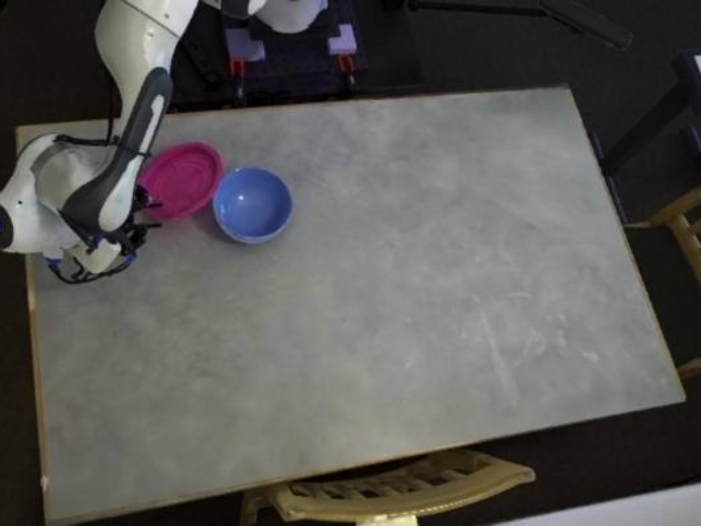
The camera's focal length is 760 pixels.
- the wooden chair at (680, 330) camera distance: 193 cm
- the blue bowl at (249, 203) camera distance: 149 cm
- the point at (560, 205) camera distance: 165 cm
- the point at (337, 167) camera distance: 157 cm
